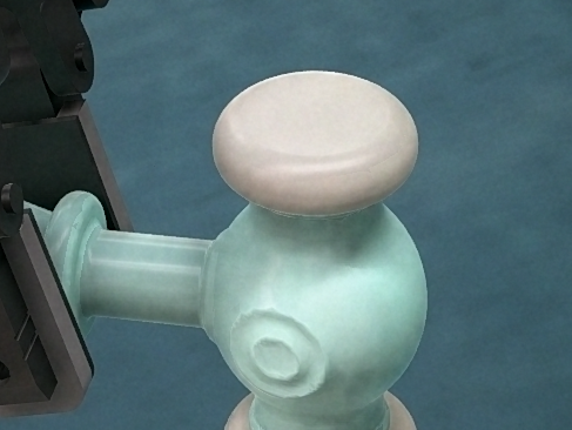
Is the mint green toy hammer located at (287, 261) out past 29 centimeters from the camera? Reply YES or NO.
YES.

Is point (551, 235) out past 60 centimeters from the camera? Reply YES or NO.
YES.

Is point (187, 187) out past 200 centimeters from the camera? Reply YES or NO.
NO.

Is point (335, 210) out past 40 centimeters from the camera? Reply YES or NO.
YES.

